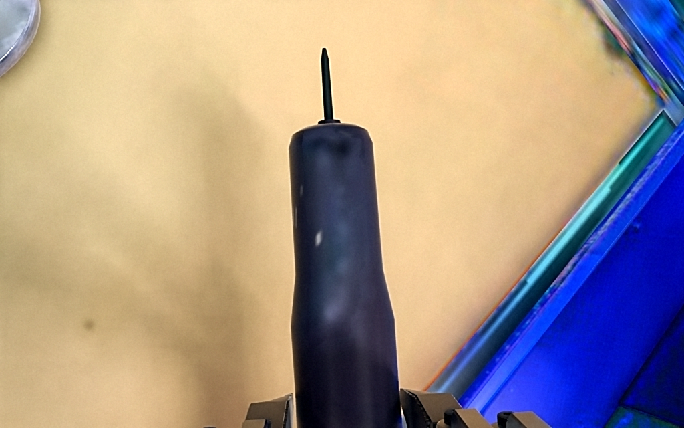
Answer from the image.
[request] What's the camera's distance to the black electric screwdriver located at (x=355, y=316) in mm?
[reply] 204 mm or so.
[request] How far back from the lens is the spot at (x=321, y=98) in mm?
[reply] 292 mm, roughly.
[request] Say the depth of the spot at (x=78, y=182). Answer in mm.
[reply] Close to 257 mm.
